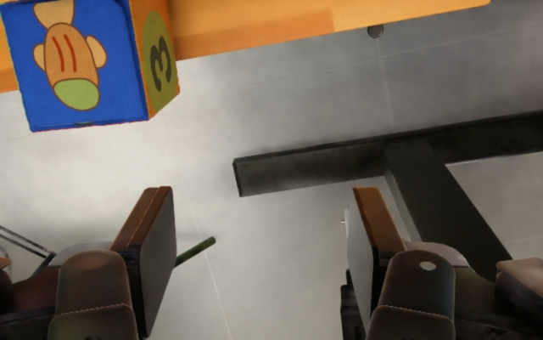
In which lateral direction, left or right, does the point at (x=36, y=19) sit relative to the gripper? Answer: Left
Is the robot's tool lined up with the point at (x=349, y=25), allowing 3 centimetres of error? Write 1 for yes and 0 for no. Answer: 0
Along the approach direction, how far is the point at (x=36, y=38) past the fingertips, in cm? Answer: 18.0 centimetres
In the image from the wrist camera, what shift lines the gripper up on the point at (x=36, y=38), in cm? Answer: Left: 12.9 centimetres / up: 2.8 centimetres
